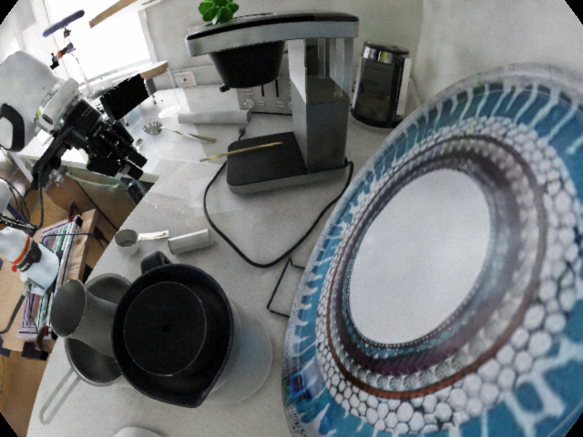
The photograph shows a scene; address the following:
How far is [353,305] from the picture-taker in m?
0.232

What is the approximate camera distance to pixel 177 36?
2.704 feet

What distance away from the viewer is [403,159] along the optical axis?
0.935 ft

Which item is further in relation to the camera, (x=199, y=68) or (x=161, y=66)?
(x=199, y=68)

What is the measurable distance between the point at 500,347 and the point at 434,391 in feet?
0.158

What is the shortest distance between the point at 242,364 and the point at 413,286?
0.567 feet

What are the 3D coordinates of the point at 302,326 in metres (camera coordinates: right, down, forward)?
(0.016, 0.150, 0.313)

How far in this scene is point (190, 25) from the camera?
2.518 feet

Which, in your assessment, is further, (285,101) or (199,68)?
(199,68)

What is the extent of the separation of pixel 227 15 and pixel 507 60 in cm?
37.9

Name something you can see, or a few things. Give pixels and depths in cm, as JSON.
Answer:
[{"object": "cylindrical kitchen appliance", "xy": [374, 109], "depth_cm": 59.9}, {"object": "silver pot", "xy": [87, 357], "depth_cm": 24.0}, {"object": "black power cord", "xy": [260, 266], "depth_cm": 38.8}, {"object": "silver steel cup", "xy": [66, 308], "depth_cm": 21.5}]

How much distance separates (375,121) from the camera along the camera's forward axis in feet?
2.041

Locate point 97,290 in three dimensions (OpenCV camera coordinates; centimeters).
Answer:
(-31.7, 11.9, 29.3)

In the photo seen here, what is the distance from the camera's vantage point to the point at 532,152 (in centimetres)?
10.2

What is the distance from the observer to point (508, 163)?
122 millimetres

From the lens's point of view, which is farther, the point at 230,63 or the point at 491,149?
the point at 230,63

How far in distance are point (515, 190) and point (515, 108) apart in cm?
8.5

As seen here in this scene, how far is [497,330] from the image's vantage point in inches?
3.38
